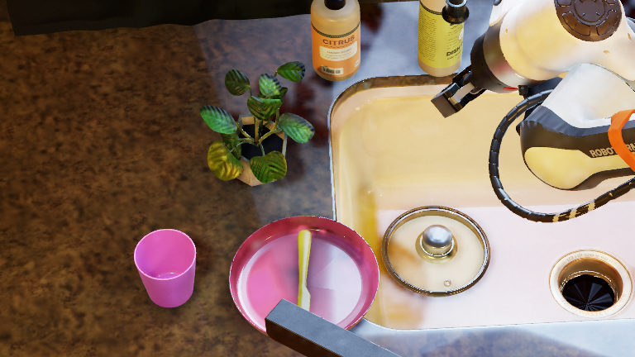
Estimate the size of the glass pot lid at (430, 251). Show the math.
True span ≈ 15.5 cm
Endpoints: (381, 251), (490, 251)
Span in the image = 490 - 381 = 109 px
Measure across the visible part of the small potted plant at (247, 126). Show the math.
True span ≈ 12.0 cm
Endpoints: (216, 131), (304, 118)
Span in the image = √((304 - 216)² + (131 - 118)²) = 89 px
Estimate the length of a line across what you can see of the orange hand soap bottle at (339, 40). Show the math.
True span ≈ 6.5 cm
Endpoints: (311, 40), (360, 40)
Span in the image = 360 - 311 = 49 px
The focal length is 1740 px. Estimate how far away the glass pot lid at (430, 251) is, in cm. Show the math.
Depth = focal length · true span / span in the image = 1740 · 15.5 / 109 = 247.4 cm
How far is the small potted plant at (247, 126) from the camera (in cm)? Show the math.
Depth = focal length · true span / span in the image = 1740 · 12.0 / 89 = 234.6 cm
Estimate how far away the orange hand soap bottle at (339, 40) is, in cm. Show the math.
Depth = focal length · true span / span in the image = 1740 · 6.5 / 49 = 230.8 cm
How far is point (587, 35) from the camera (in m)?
1.736
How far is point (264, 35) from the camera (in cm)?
244.4
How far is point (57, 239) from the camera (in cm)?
223.9
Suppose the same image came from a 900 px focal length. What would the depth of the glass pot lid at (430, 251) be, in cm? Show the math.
Depth = focal length · true span / span in the image = 900 · 15.5 / 109 = 128.0 cm
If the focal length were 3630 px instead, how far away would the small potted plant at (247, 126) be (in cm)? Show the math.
Depth = focal length · true span / span in the image = 3630 · 12.0 / 89 = 489.4 cm
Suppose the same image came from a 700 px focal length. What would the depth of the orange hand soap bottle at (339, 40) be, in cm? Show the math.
Depth = focal length · true span / span in the image = 700 · 6.5 / 49 = 92.9 cm
